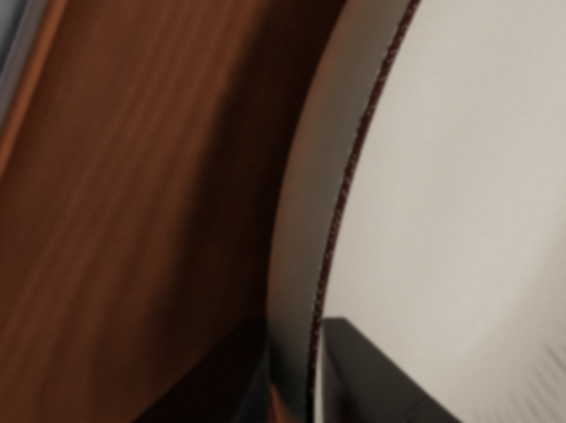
the point at (306, 90) depth beyond the point at (377, 52) = 5.3 centimeters.
camera depth of the point at (497, 398) = 24.4 centimeters.
distance from camera to the point at (499, 145) = 21.4 centimeters.
the point at (29, 36) distance from lens = 12.3 centimeters.
d(the point at (497, 398), the point at (29, 36)) = 16.9 centimeters.
sensor-to-point at (506, 65) distance = 20.2 centimeters.
